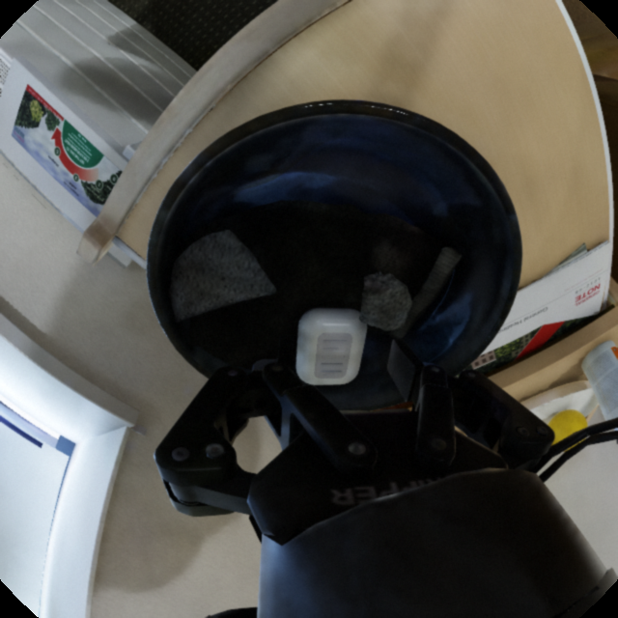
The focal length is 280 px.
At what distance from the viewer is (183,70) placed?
396 mm

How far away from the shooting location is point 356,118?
84mm

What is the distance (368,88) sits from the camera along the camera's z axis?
10.9 cm

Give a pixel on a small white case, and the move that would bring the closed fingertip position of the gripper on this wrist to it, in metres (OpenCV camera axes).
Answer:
[337,337], offset (-0.002, -0.007, 0.001)

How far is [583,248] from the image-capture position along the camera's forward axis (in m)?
0.151

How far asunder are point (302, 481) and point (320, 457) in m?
0.011

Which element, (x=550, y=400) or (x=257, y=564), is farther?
(x=257, y=564)

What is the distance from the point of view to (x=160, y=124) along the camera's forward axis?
0.391 feet

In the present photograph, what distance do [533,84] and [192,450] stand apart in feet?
0.758

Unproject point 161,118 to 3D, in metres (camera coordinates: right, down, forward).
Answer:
(-0.082, -0.106, 0.117)

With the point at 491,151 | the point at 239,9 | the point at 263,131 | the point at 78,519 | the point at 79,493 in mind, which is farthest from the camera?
the point at 239,9

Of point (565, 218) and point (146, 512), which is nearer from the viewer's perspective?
point (565, 218)

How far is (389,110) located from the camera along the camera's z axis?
0.069 meters

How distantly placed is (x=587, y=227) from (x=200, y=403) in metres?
0.282

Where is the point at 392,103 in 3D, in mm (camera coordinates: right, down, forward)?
(43, -104, 113)

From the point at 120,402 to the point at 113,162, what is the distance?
0.772 feet

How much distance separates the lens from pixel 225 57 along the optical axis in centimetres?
9.6

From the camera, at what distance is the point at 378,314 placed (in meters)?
0.147
